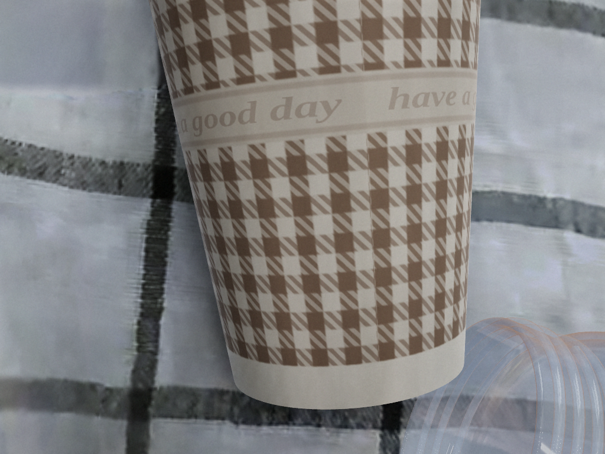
If I'm looking through this camera, how far away is the spot at [56, 306] in cm? Don't use digits. Sixteen centimetres
Does the spot at [20, 71] sit beyond the 20 centimetres mark from the camera? No
Depth of the spot at [187, 382] from the viewer in cm? Don't use digits. Seventeen centimetres
